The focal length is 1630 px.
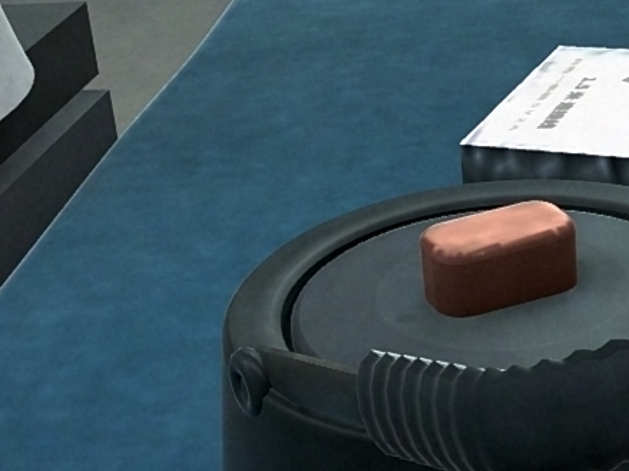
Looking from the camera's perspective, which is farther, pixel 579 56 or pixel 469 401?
pixel 579 56

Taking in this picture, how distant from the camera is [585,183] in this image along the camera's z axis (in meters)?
0.25

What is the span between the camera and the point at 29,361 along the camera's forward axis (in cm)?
35.8

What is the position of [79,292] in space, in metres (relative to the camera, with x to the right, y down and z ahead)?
(-0.056, 0.014, 0.386)

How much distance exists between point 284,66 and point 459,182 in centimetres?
11.7

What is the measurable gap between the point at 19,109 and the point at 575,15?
0.600 ft

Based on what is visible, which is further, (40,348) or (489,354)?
(40,348)

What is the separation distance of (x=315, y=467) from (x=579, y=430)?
5.8cm

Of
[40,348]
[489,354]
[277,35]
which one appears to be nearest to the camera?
[489,354]

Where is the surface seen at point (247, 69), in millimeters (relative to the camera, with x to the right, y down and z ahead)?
(-22, -53, 520)

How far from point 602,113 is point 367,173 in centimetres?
7.3

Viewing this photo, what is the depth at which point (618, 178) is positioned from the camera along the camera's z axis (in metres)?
0.36

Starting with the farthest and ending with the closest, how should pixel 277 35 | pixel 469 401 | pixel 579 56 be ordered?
1. pixel 277 35
2. pixel 579 56
3. pixel 469 401

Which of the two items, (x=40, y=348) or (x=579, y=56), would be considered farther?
(x=579, y=56)

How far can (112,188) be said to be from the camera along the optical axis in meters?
0.44

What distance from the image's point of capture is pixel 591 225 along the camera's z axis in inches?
9.47

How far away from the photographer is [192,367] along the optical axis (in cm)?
34.7

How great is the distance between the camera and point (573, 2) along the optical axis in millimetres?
544

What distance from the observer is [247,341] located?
220mm

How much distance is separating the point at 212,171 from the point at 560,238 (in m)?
0.24

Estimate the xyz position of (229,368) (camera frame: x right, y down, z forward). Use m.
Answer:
(-0.011, 0.017, 0.213)

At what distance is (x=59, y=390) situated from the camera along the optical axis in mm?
344

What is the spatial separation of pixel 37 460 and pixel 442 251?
0.13 m
